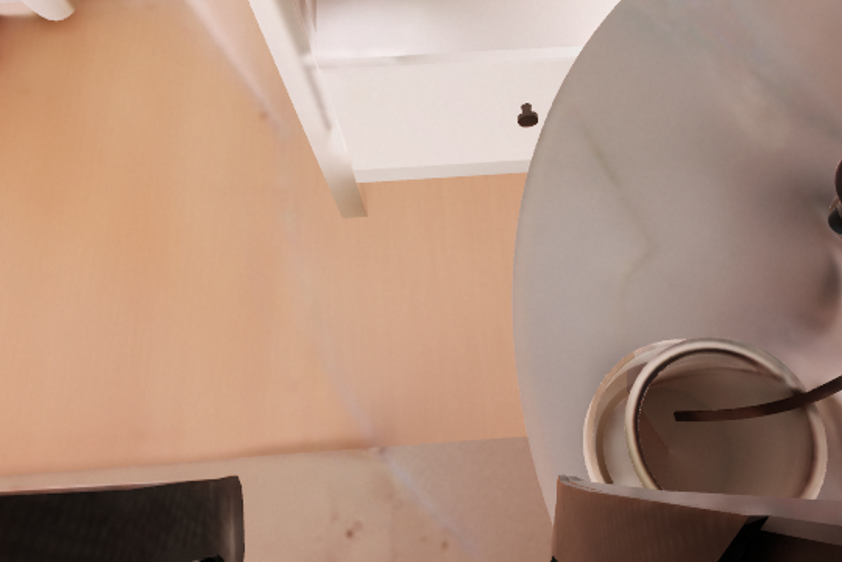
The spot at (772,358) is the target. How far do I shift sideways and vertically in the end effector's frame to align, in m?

0.141 m right, 0.015 m down

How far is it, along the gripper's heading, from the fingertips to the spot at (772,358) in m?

0.181 m

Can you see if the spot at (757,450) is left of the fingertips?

No

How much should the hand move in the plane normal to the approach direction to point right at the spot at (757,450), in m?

0.150 m right, 0.068 m down

